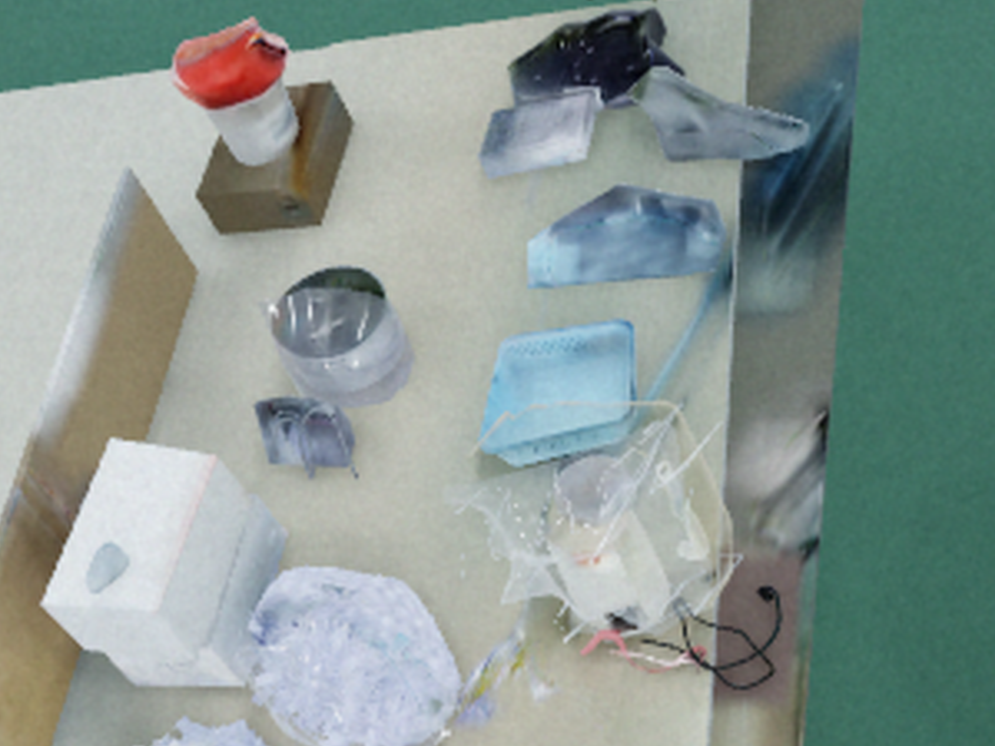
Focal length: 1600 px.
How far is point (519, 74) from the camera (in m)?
3.159
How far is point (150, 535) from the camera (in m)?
2.489
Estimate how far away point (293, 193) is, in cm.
317.9
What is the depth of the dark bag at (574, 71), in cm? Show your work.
Actual span ≈ 30.0 cm
Edge pixels: (510, 90), (659, 47)
Span in pixels = √((659 − 510)² + (90 − 47)²) = 155 px
Distance = focal length × actual span / span in pixels = 1600 × 30.0 / 155 = 309.7 cm
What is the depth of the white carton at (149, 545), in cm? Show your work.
Actual span ≈ 33.9 cm
Edge pixels: (112, 652), (183, 451)
Span in pixels = √((183 − 112)² + (652 − 451)²) = 213 px
Distance = focal length × actual span / span in pixels = 1600 × 33.9 / 213 = 254.6 cm
